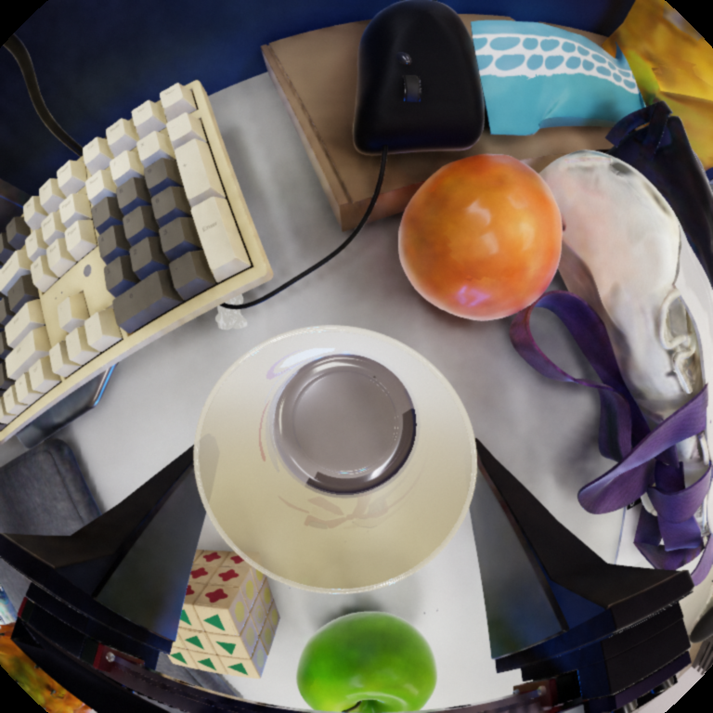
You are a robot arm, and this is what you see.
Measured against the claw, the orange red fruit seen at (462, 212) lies right.
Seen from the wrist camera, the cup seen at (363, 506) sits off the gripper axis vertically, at 4.6 centimeters down.
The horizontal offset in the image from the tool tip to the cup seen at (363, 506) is 0.9 centimeters to the right.
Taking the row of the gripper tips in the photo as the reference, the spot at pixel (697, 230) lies above it.
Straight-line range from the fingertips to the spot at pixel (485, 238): 9.0 centimeters.
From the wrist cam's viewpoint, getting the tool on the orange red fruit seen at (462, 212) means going up.
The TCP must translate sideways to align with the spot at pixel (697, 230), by 17.3 centimeters to the right.
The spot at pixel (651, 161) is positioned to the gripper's right.
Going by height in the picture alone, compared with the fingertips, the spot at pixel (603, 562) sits lower.
